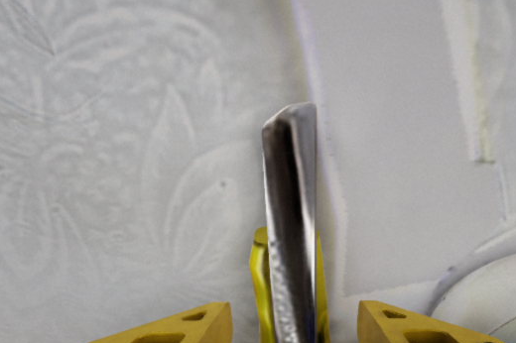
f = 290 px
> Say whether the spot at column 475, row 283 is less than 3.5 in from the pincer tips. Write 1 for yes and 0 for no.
1
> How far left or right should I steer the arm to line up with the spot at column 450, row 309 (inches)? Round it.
right 2
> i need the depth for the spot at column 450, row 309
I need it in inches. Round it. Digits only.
4
